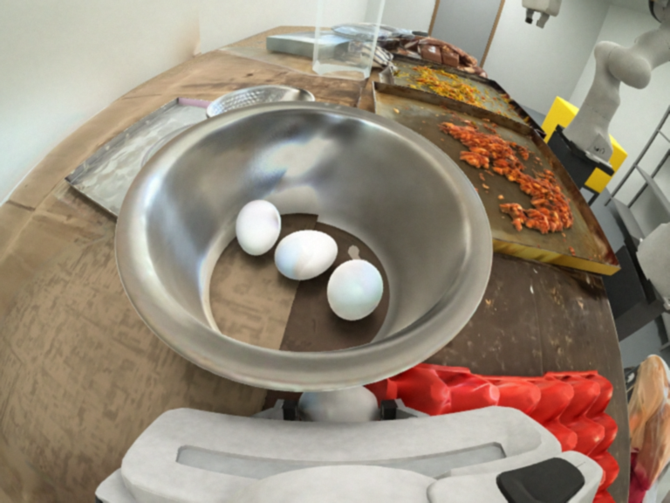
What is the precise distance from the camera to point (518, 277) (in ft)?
1.018

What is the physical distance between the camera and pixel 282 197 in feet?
1.016

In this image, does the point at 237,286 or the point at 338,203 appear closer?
the point at 237,286

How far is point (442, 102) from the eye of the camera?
587 millimetres

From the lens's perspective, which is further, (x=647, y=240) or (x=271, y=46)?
(x=271, y=46)

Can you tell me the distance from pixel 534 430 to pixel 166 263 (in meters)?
0.229

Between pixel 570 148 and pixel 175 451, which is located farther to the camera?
pixel 570 148

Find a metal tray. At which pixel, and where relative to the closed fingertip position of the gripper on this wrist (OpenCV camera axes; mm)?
(505, 103), offset (569, -607, 581)

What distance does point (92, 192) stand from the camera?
0.328m

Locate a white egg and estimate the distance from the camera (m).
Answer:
(259, 230), 0.257 m

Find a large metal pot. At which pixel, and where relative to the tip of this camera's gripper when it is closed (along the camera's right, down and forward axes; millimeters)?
(183, 210), offset (-126, -145, 27)

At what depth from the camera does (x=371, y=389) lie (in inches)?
7.78

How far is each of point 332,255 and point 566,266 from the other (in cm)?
36.0

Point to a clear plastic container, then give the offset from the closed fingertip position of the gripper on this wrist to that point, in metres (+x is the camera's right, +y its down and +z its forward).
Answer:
(343, 36), offset (0.016, -0.604, 0.353)

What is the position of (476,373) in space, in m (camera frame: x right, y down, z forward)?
(0.134, 0.115, 0.235)

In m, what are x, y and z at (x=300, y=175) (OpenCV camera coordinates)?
(-0.036, -0.079, 0.295)

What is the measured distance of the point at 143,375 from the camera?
195 mm

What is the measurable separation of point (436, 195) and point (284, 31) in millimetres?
1565

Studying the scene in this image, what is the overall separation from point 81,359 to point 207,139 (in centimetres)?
24.2

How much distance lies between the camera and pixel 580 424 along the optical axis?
17.2cm

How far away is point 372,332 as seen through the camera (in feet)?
0.826

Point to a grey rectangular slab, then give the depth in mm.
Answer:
(304,44), 735 mm

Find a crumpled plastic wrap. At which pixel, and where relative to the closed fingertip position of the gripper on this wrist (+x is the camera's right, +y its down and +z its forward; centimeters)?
[389, 31], offset (22.0, -101.1, 74.5)
